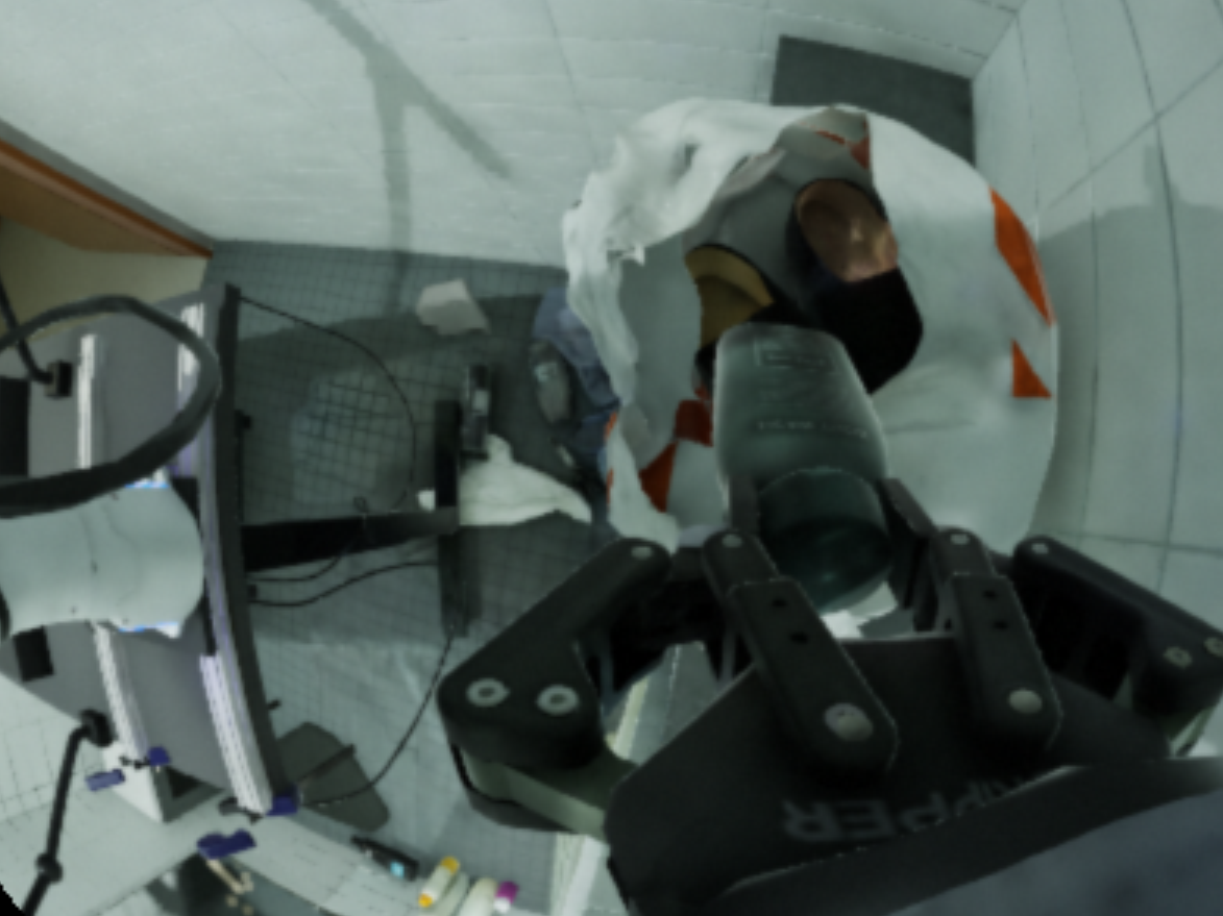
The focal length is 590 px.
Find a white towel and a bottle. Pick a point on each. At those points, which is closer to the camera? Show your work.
White towel: pixel (508, 492), depth ≈ 136.5 cm
Bottle: pixel (805, 382), depth ≈ 19.9 cm
Depths: 19.9 < 136.5
Answer: bottle
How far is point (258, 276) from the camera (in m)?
1.479
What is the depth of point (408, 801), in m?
1.245
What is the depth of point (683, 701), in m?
0.435
